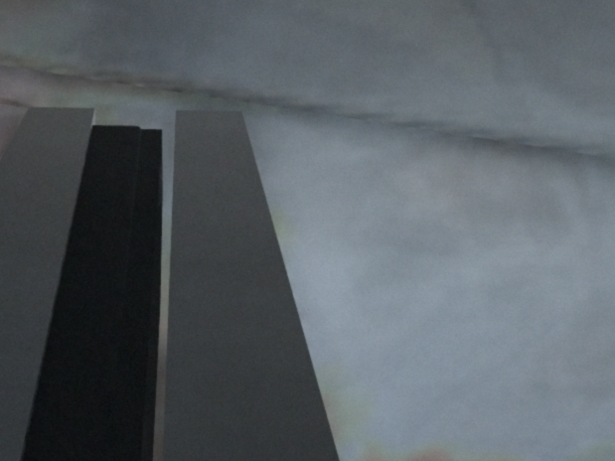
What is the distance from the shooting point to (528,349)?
0.368 feet

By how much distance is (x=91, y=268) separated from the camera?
0.197ft

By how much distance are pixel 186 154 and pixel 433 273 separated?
1.60 inches

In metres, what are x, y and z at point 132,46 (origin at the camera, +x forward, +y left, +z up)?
(0.093, 0.013, 0.013)

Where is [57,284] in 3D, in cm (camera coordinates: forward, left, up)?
(5.7, 1.1, -0.2)

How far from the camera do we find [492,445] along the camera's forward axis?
4.50 inches

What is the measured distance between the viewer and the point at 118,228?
0.064 metres

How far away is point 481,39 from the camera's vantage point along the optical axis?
90mm

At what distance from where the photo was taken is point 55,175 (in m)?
0.069

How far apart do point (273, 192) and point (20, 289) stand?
5.2 centimetres

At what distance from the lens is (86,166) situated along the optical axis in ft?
0.234

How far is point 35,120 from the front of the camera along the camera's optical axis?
0.076 meters

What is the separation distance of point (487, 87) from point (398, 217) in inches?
0.77

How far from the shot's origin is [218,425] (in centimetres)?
4.8

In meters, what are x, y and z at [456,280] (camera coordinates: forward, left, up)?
(0.109, -0.012, -0.004)

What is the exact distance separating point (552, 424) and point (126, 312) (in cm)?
6.4

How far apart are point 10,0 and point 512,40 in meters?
0.036

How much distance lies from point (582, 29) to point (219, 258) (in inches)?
1.54
